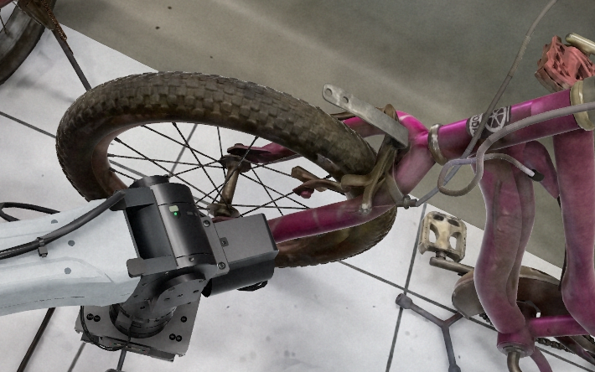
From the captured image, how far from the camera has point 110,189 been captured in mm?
796

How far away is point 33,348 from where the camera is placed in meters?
0.772

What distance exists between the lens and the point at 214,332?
2.839 feet

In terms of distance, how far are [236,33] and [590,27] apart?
1.965ft

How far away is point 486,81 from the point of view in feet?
3.930

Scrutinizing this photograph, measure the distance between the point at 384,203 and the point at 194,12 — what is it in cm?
65.9

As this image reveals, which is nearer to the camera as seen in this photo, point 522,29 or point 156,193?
point 156,193

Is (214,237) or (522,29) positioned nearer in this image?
(214,237)

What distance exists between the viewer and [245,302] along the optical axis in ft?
2.951

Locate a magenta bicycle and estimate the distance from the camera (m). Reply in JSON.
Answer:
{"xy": [492, 290], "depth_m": 0.768}

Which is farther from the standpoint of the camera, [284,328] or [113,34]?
[113,34]

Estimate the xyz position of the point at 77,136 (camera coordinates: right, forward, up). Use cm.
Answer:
(-22.7, 66.9, 5.0)

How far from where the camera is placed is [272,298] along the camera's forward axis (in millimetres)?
915

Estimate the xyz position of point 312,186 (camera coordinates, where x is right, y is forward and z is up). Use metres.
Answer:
(0.015, 0.638, -0.001)

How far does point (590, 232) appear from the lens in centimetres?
63.1

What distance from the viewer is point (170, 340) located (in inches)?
23.11

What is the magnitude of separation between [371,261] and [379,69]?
0.393 metres

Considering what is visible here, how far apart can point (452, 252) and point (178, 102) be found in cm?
52.0
